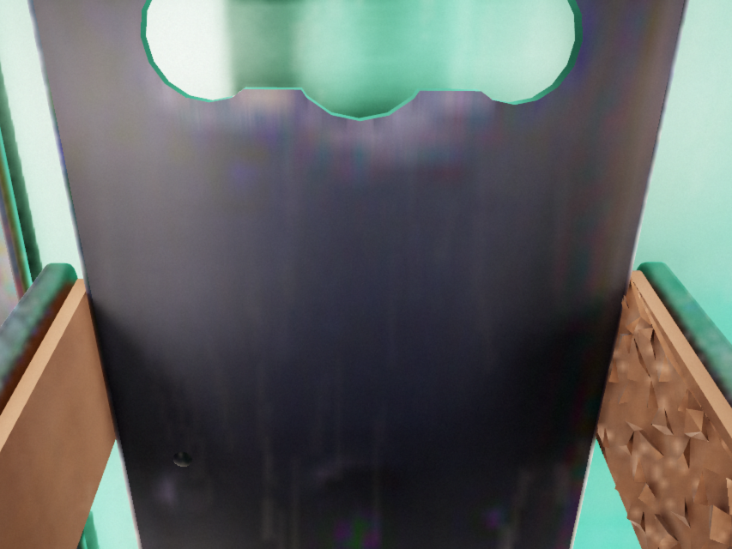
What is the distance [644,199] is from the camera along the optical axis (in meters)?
0.074

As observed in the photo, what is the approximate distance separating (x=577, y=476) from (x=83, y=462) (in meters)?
0.073

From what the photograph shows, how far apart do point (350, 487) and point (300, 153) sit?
0.053m

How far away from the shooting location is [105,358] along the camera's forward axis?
7.8 cm

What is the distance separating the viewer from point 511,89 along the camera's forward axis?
0.358 ft

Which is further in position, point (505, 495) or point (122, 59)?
point (505, 495)

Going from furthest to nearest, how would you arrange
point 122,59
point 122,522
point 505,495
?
1. point 122,522
2. point 505,495
3. point 122,59

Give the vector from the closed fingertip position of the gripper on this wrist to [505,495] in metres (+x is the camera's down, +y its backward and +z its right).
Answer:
(0.026, -0.005, 0.024)

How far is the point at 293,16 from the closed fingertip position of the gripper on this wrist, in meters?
0.059

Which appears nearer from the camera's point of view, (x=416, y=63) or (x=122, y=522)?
(x=416, y=63)

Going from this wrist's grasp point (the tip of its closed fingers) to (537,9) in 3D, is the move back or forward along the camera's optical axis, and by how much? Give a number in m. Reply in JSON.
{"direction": "forward", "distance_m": 0.017}

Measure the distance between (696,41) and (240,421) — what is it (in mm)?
104

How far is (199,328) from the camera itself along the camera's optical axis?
7.7 centimetres

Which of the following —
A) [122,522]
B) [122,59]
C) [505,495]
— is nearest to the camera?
[122,59]

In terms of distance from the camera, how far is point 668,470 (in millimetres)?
69

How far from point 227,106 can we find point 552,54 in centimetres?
6.8

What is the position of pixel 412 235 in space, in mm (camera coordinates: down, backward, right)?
(-5, -73, 6)

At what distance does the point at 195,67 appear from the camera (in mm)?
105

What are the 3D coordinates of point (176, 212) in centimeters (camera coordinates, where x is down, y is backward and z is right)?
(-0.8, -7.0, -2.4)

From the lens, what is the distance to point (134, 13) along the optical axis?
61 millimetres

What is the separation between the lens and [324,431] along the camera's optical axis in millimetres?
85

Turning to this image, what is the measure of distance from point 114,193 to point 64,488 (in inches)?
1.45

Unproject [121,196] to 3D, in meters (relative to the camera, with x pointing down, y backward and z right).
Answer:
(-0.010, -0.069, -0.030)

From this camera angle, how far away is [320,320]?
78 mm

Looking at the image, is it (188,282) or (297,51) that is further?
(297,51)

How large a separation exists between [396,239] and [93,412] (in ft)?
0.155

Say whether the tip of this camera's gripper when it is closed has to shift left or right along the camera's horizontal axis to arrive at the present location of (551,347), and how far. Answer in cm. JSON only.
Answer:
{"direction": "right", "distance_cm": 2.8}
